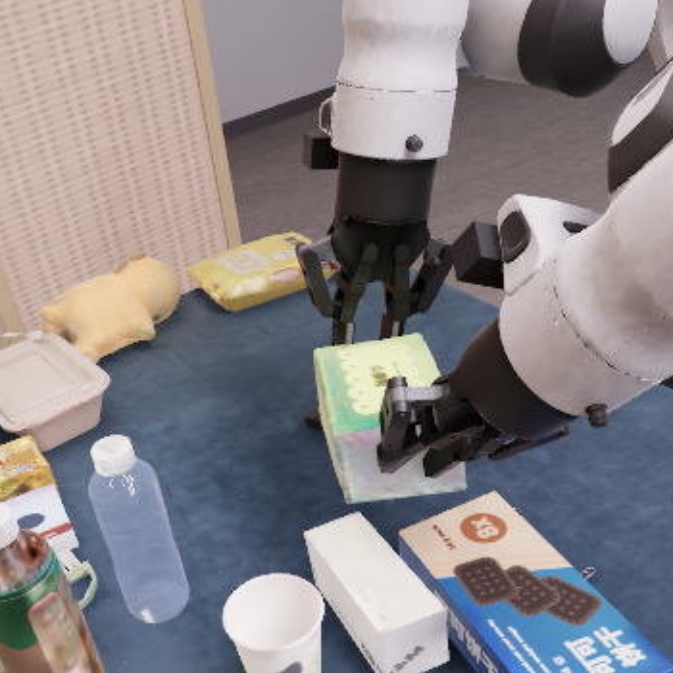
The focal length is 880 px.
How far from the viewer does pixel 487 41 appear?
26.66 inches

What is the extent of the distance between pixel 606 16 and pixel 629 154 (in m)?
0.20

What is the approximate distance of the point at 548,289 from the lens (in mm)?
462

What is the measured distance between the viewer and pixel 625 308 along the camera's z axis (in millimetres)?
430

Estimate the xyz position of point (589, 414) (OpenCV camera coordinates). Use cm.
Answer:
(13.2, 4.3, 47.6)

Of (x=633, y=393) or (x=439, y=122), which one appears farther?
(x=439, y=122)

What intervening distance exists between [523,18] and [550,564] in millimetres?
391

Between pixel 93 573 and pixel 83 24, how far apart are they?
90.1cm

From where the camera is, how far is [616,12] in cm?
62.4

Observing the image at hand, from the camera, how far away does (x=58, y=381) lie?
97.9cm

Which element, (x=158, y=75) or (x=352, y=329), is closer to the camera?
(x=352, y=329)

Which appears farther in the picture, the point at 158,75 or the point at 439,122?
the point at 158,75

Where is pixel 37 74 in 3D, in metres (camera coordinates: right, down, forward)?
(-0.442, -0.379, 1.312)

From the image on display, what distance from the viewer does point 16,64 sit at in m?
1.29

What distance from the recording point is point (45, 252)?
1398 mm

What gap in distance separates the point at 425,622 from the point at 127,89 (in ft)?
3.51

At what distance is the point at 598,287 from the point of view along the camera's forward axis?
1.436 ft
